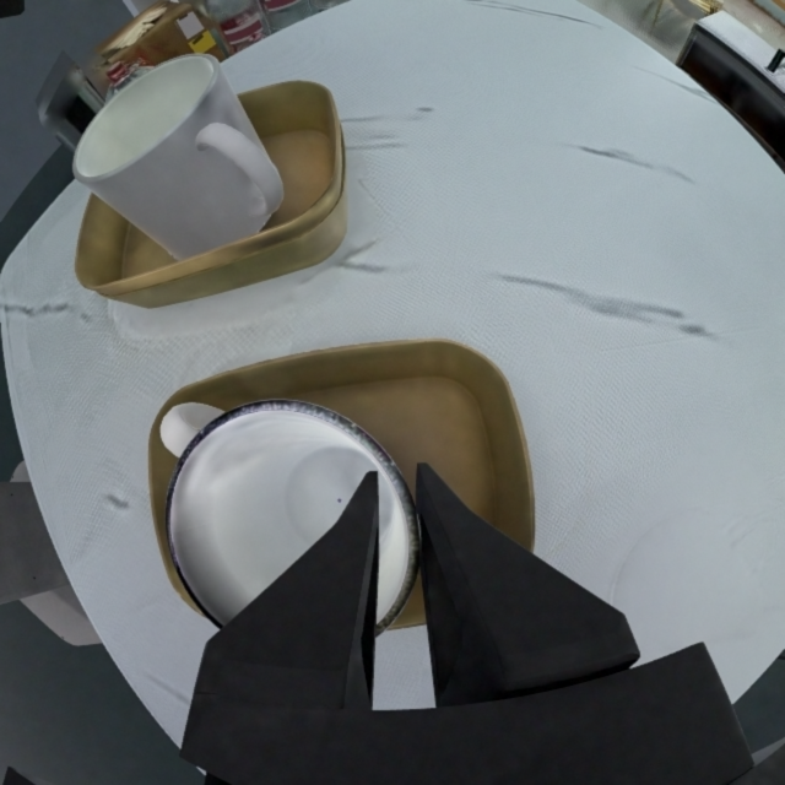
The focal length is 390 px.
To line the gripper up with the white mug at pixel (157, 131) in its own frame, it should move 135 mm left and 132 mm up.
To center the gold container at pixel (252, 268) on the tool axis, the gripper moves 70 mm left and 44 mm up.
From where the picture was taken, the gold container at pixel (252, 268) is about 185 mm away.
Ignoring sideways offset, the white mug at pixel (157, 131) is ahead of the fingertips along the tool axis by 136 mm.
